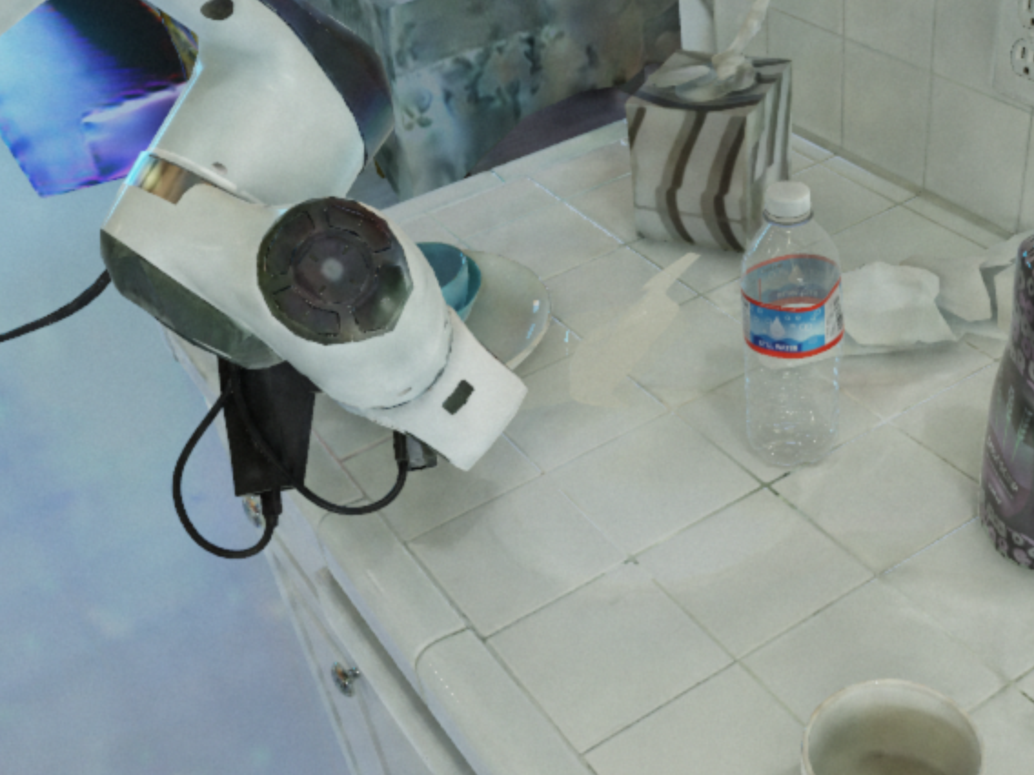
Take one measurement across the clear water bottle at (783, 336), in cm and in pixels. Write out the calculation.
Physical span ≈ 6.7 cm
Opposite edges: (740, 340), (844, 332)
Apparent span = √((844 - 740)² + (340 - 332)²) = 104 px
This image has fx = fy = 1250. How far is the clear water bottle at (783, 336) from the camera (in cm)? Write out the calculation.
Depth = focal length × physical span / apparent span = 1250 × 6.7 / 104 = 80.5 cm
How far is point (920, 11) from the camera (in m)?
1.055
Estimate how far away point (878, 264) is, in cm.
95.7
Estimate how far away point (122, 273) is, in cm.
62.2
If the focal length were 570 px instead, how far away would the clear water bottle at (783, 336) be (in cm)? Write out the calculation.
Depth = focal length × physical span / apparent span = 570 × 6.7 / 104 = 36.7 cm
